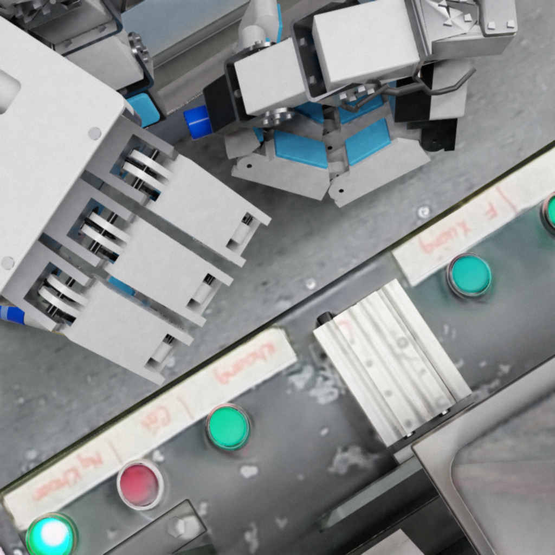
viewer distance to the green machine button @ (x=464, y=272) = 59.4 centimeters
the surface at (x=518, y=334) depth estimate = 59.7 centimeters
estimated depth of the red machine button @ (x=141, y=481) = 58.2 centimeters
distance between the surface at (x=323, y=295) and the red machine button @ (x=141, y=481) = 15.3 centimeters
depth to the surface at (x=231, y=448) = 58.8 centimeters
